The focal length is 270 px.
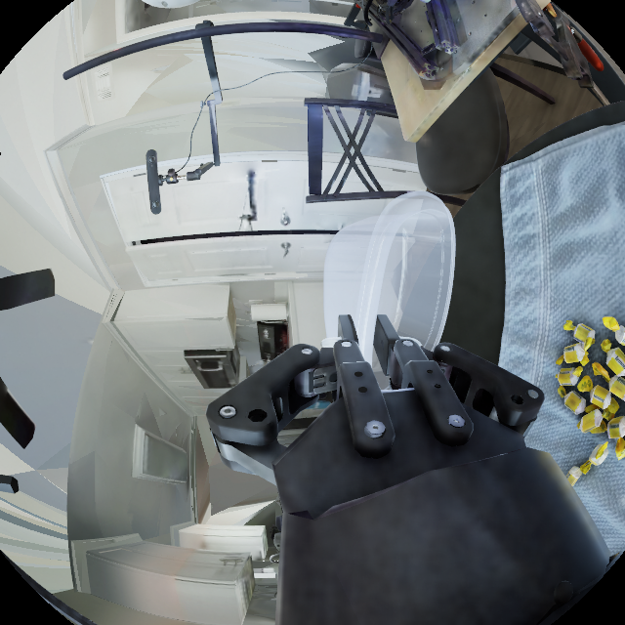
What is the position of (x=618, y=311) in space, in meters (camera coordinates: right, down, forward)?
(0.248, -0.001, 0.117)

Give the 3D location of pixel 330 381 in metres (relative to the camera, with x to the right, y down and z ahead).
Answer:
(0.008, 0.031, 0.120)

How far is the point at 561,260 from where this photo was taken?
17.6cm

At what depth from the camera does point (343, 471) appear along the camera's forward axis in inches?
2.42

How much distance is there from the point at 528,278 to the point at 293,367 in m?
0.272

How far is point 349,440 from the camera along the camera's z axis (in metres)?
0.072

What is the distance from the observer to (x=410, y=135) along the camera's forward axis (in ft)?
1.306

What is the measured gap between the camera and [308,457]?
0.218ft

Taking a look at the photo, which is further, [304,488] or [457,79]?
[457,79]

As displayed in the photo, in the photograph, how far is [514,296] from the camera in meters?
0.246

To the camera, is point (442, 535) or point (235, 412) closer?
point (442, 535)

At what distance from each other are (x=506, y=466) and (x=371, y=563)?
0.027 metres

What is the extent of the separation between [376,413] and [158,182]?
0.715 meters

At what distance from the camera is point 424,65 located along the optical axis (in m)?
0.253

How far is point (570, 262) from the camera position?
0.164m

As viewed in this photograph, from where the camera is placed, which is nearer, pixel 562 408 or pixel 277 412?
pixel 277 412

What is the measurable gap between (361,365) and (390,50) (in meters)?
0.675
